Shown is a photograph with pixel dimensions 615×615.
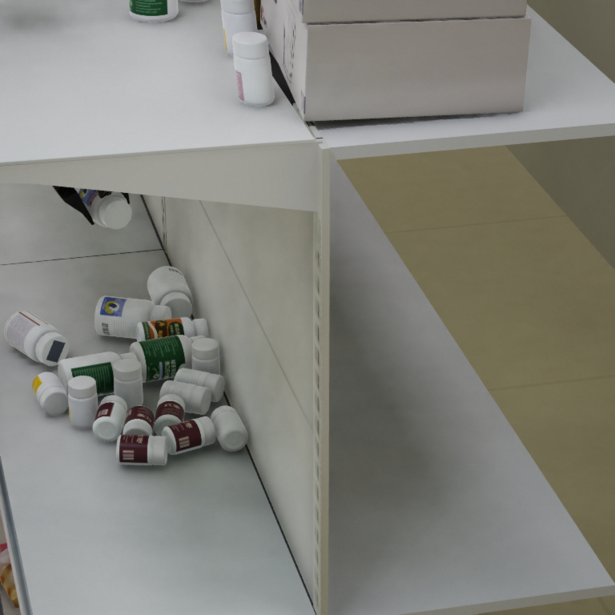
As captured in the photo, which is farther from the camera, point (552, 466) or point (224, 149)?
point (552, 466)

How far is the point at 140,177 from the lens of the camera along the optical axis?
1674 mm

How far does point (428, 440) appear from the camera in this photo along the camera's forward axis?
2.241 metres

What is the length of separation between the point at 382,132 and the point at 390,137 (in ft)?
0.044

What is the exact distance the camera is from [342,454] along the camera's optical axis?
2.214 meters

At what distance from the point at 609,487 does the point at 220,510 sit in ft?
5.471

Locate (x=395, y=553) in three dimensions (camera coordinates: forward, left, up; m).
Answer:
(2.032, -0.091, -0.256)

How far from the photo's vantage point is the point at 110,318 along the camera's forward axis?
242.9 centimetres

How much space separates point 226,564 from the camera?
2.000m

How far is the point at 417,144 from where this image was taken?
171.7 centimetres

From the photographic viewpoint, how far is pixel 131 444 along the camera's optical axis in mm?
2159

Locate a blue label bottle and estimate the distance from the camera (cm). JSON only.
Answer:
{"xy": [126, 320], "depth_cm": 242.5}

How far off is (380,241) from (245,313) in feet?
2.072

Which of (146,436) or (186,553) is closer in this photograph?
(186,553)

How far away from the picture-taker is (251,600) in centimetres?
194.2

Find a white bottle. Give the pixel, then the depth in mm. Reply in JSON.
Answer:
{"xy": [23, 335], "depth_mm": 2382}

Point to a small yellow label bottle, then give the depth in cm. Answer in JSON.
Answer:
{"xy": [43, 380], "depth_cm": 228.7}

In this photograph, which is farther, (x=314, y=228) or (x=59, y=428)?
(x=59, y=428)

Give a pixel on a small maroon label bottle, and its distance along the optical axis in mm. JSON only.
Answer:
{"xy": [110, 412], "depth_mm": 2219}

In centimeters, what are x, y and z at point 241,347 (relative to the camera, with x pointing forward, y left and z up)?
(218.6, 7.4, -4.4)

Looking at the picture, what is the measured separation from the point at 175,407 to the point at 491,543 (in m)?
0.410
